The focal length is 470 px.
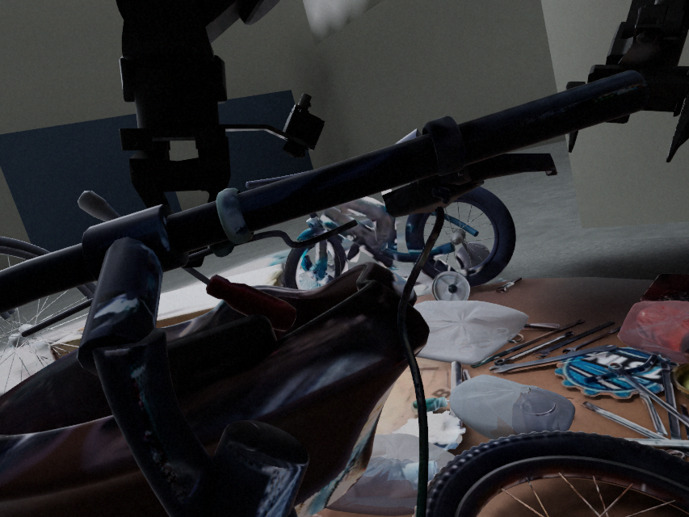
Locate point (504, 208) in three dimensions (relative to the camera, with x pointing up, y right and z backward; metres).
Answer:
(0.163, 0.515, -1.550)

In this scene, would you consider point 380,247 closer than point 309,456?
No

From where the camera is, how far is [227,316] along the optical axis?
42.4 cm

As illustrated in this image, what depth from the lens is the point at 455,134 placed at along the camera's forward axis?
242 millimetres

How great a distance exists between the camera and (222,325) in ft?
0.89

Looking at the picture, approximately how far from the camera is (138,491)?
282 mm

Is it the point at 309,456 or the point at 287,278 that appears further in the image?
the point at 287,278

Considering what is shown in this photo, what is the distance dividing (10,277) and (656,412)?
94.5cm

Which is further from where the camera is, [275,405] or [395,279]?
[395,279]

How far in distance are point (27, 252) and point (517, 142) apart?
156.3cm

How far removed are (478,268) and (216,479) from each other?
5.009ft

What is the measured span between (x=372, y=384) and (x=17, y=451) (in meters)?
0.22

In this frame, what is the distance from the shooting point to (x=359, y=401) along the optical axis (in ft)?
0.93

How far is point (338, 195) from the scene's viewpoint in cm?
25.0

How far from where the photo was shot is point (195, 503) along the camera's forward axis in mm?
203

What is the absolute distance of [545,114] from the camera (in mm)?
247

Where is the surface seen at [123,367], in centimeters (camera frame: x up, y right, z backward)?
(-4.4, -9.0, -19.1)

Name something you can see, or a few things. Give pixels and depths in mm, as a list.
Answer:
- translucent plastic bag (455,341): 1193 mm
- red handled screwdriver (275,308): 380 mm
- black bicycle wheel (686,489): 598 mm
